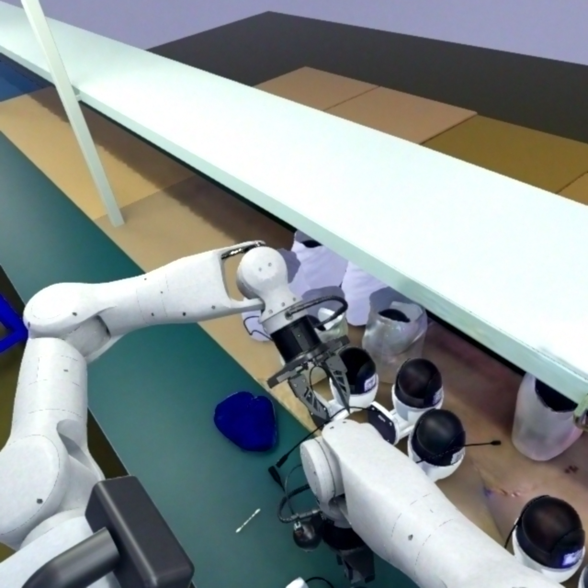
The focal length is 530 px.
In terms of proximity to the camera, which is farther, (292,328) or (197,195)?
(197,195)

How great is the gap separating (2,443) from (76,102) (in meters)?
1.467

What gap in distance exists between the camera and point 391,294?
52.71 inches

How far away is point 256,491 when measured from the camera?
3.688 feet

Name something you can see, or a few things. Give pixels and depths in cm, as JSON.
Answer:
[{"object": "translucent plastic bag", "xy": [545, 426], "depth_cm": 104.0}, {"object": "dark blue cloth", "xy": [250, 412], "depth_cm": 125.5}]

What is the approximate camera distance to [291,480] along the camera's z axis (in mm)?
1134

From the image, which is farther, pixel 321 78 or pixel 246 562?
pixel 321 78

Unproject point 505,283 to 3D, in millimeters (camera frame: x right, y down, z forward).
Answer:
(298, -15, 749)

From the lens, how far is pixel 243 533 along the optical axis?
41.63 inches

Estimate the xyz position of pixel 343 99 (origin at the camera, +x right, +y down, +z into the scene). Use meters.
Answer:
(0.155, -0.615, 1.683)

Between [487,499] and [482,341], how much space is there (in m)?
0.480

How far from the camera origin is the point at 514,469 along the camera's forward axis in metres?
1.083

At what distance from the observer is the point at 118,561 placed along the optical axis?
0.435 metres

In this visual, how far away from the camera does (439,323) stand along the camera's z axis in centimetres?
143.4

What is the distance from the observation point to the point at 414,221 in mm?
895

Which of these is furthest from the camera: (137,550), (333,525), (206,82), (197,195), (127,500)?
(197,195)

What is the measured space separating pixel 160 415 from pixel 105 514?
876mm

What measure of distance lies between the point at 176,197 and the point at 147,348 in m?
0.849
